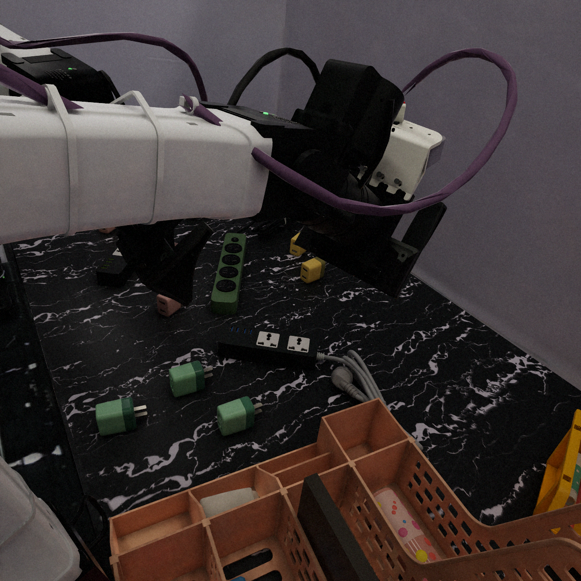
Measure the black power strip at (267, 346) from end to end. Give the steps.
Physical size ≈ 17.1 cm
Edges: (217, 339), (324, 355)
Size in the image = √((324 - 217)² + (355 - 339)²) = 108 px
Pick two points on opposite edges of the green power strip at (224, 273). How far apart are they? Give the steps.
Physical size ≈ 4.8 cm
Edges: (216, 272), (241, 275)
Size in the image = √((241 - 216)² + (275 - 272)²) = 25 px
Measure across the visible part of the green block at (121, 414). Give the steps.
Physical size ≈ 4.4 cm
Edges: (118, 399), (125, 431)
Size in the image = √((125 - 118)² + (431 - 399)²) = 33 px
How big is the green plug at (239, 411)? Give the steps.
Physical size ≈ 4.3 cm
Edges: (235, 399), (245, 429)
Size in the image = √((245 - 235)² + (429 - 399)²) = 32 px
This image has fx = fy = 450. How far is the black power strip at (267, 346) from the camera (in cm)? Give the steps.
Depth = focal length · physical size / size in the image = 450 · 17.1 / 108 = 71.3 cm
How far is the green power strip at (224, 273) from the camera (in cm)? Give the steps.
Depth = focal length · physical size / size in the image = 450 · 4.8 / 25 = 86.4 cm
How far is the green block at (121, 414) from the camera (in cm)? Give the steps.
Depth = focal length · physical size / size in the image = 450 · 4.4 / 33 = 60.0 cm
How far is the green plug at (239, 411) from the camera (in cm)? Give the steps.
Depth = focal length · physical size / size in the image = 450 · 4.3 / 32 = 60.5 cm
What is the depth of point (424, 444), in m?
0.621
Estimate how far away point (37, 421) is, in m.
0.601
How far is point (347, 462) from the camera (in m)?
0.485
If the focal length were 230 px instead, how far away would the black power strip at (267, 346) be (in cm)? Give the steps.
Depth = focal length · physical size / size in the image = 230 · 17.1 / 108 = 36.4 cm
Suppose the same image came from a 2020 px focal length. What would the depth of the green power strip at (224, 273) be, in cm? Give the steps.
Depth = focal length · physical size / size in the image = 2020 · 4.8 / 25 = 387.8 cm
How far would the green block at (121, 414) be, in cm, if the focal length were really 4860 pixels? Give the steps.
Depth = focal length · physical size / size in the image = 4860 · 4.4 / 33 = 648.0 cm
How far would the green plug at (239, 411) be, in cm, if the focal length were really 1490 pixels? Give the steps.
Depth = focal length · physical size / size in the image = 1490 · 4.3 / 32 = 200.2 cm
